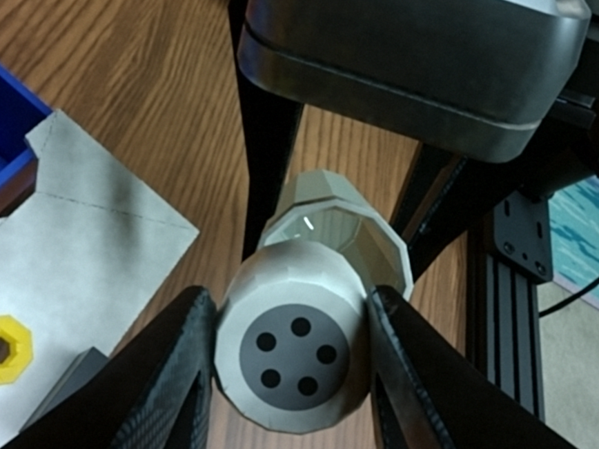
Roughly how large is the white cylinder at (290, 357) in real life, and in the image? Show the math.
Actual span ≈ 3.7 cm
Edge pixels: (290, 238), (290, 434)
Apparent span = 434 - 238 = 196 px
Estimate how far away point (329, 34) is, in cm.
6.9
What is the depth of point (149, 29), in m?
0.362
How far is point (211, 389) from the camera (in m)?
0.102
